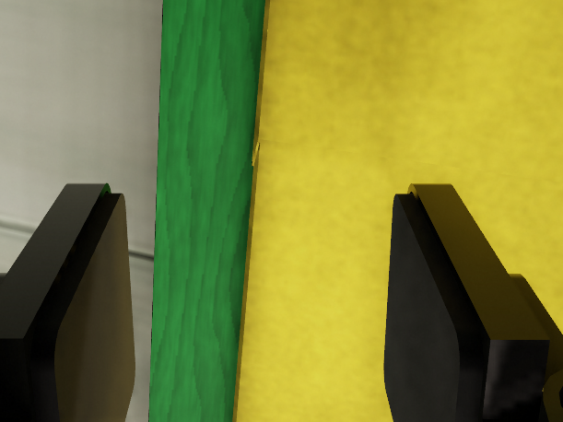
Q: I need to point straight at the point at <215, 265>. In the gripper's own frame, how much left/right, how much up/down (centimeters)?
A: 0.9 cm to the left, then 1.8 cm down.
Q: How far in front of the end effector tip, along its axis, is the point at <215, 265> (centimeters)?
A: ~4.0 cm.
